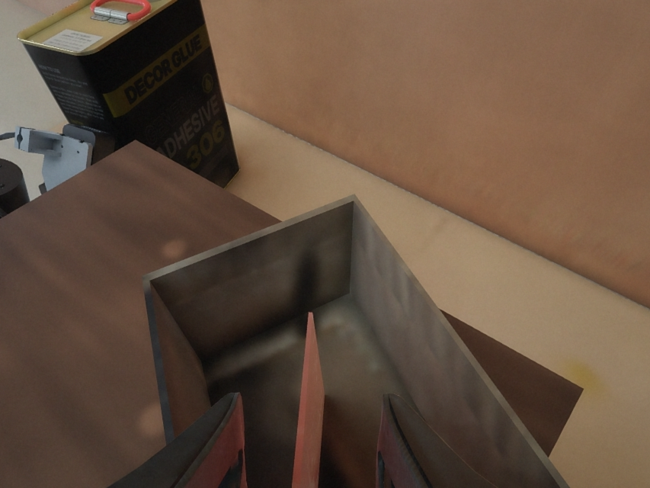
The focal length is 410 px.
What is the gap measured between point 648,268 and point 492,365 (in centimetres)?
34.9

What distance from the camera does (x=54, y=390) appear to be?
0.641 feet

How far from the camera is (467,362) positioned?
0.124m

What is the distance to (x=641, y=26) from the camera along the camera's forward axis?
1.032 ft

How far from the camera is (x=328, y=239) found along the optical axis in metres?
0.175

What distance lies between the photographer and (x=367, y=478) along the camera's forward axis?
0.539 ft

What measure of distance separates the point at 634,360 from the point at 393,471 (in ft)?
1.521

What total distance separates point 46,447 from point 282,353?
0.356 ft

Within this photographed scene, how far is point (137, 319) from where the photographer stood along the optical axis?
0.218m

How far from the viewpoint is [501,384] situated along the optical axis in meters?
0.193

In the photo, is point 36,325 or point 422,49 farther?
point 422,49

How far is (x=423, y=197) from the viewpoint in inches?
22.63

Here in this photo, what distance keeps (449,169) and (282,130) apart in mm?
294

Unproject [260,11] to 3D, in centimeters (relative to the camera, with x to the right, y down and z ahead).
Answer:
(-8.5, -30.7, 54.7)

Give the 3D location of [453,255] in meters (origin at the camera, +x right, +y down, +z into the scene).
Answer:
(0.157, 0.014, 0.507)

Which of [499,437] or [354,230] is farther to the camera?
[354,230]

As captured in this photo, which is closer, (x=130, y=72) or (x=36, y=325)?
(x=36, y=325)
